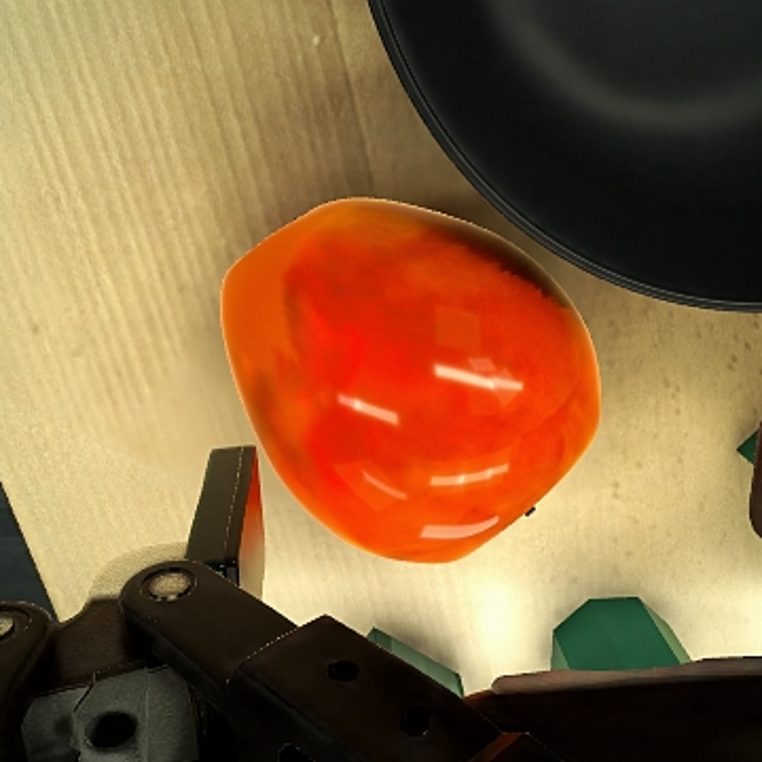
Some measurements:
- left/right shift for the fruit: Left: 0.5 in
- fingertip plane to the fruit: 0.8 in
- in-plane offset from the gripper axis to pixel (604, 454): Right: 2.0 in; down: 1.6 in
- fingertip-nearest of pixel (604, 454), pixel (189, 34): Pixel (604, 454)
